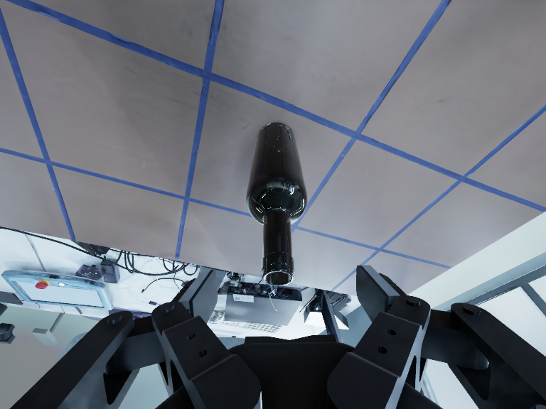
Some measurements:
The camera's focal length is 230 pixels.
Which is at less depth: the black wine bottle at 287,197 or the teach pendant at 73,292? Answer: black wine bottle
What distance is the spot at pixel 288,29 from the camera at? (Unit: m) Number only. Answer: 0.278
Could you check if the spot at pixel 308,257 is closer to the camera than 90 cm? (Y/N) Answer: Y
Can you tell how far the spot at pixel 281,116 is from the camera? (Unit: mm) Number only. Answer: 350
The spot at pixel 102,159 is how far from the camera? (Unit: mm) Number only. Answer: 402
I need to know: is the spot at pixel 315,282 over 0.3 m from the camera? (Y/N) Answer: Y
